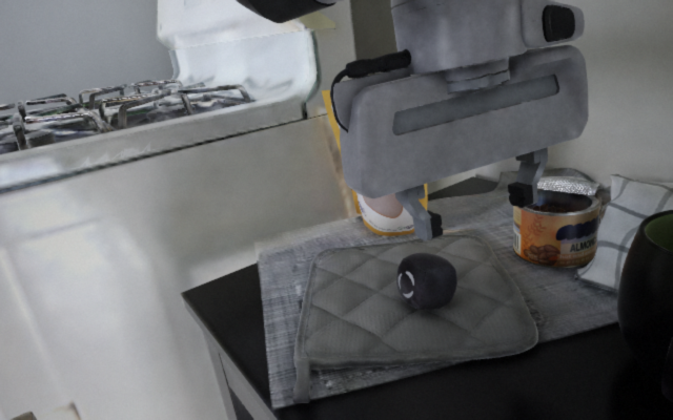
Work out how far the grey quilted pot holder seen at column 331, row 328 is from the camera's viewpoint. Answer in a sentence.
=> The camera is 42.4cm from the grey quilted pot holder seen at column 331, row 328.
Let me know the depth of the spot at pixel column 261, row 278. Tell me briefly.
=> 54.8cm or so.
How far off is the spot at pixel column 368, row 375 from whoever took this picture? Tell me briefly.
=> Approximately 37.5cm.
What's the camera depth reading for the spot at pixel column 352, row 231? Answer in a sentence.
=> It's about 63.9cm away.
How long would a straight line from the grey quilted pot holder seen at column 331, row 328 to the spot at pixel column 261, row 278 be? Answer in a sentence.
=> That's roughly 15.2cm.
